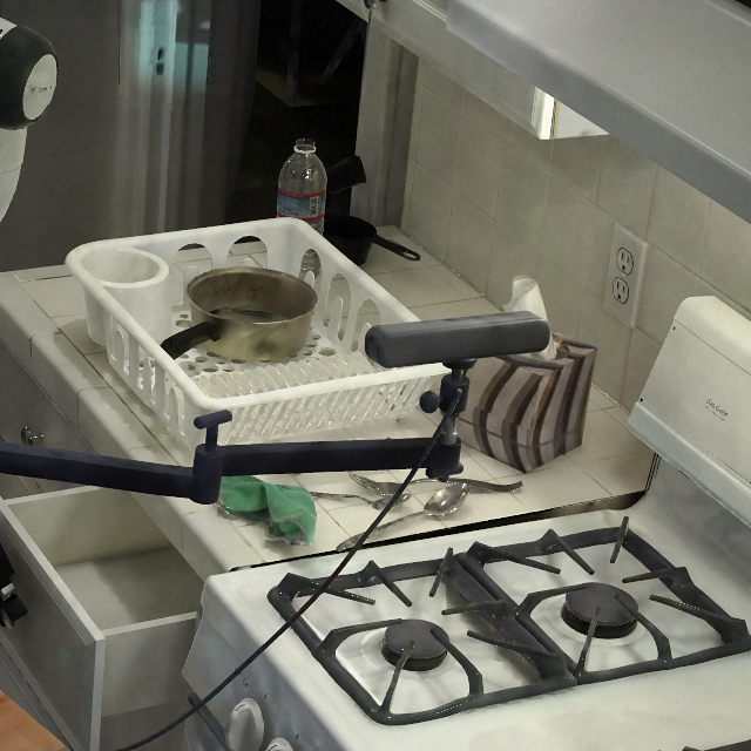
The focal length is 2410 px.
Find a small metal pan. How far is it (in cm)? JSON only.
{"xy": [252, 299], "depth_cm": 308.1}
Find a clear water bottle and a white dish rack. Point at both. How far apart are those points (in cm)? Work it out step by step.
Clear water bottle: at (311, 196), depth ≈ 315.5 cm
White dish rack: at (137, 288), depth ≈ 291.6 cm
Difference in the image plane ≈ 24.1 cm
Depth difference = 315.5 - 291.6 = 23.9 cm
Total distance = sqrt(difference in the image plane^2 + depth difference^2) = sqrt(24.1^2 + 23.9^2) = 33.9 cm
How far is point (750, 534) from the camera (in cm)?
262.6
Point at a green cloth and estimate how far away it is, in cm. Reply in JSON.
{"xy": [292, 502], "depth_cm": 260.7}
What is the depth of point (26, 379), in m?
3.076
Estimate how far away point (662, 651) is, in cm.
248.5
